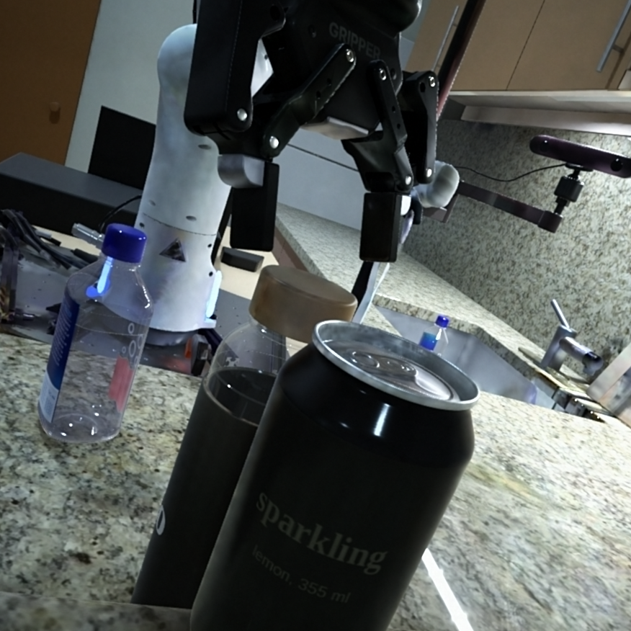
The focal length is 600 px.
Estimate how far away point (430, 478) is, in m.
0.163
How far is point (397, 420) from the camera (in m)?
0.159
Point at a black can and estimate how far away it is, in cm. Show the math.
Pixel: (279, 616)
Edges: (234, 490), (421, 559)
Span in pixels = √((421 − 234)² + (559 − 490)²) = 199 px
Real span ≈ 6.1 cm
Depth = focal length × real span / span in pixels = 600 × 6.1 / 199 = 18.4 cm
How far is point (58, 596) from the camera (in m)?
0.352
